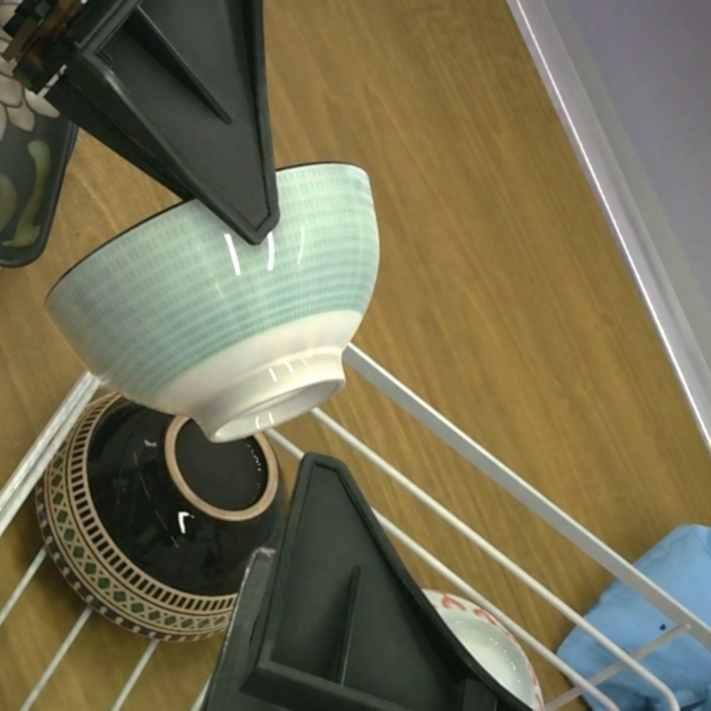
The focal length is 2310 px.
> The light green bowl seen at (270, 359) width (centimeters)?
About 9.9 cm
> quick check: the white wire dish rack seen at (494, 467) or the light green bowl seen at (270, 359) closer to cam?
The light green bowl
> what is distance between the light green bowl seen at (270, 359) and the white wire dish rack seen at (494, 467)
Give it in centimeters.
About 28.2 cm
